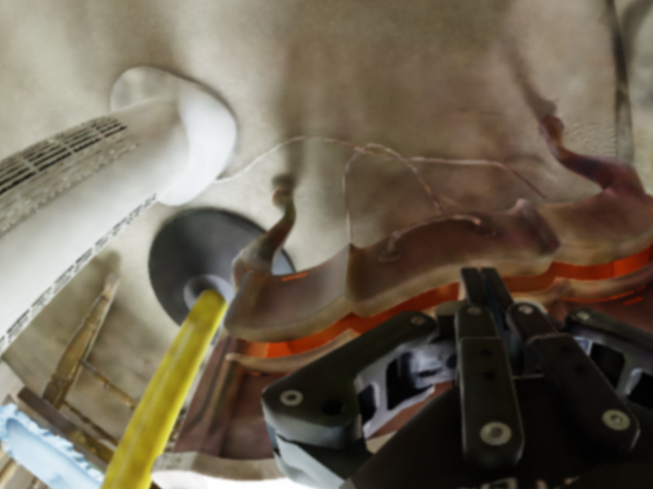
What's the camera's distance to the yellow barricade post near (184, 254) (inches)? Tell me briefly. The depth of the yellow barricade post near (184, 254) is 30.9 in.
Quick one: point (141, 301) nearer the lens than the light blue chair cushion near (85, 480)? No
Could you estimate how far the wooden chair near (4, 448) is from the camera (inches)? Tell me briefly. The distance from the camera to the wooden chair near (4, 448) is 22.7 in.
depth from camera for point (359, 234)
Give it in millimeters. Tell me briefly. The estimated depth of point (359, 234) from the camera is 771 mm.
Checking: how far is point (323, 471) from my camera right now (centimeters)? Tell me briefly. In this image, the depth of point (323, 471) is roughly 7.9 cm.
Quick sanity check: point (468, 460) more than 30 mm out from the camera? Yes
